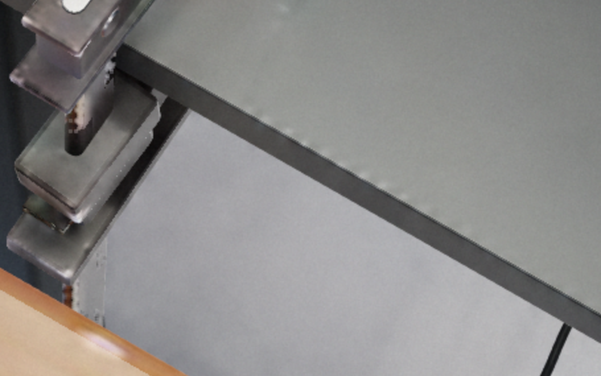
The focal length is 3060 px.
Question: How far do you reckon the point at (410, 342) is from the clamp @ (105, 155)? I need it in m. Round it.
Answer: 0.76m

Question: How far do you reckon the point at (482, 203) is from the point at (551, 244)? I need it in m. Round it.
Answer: 0.02m

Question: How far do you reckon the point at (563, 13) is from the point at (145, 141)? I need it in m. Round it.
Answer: 0.12m

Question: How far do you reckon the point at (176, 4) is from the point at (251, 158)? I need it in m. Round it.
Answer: 0.80m

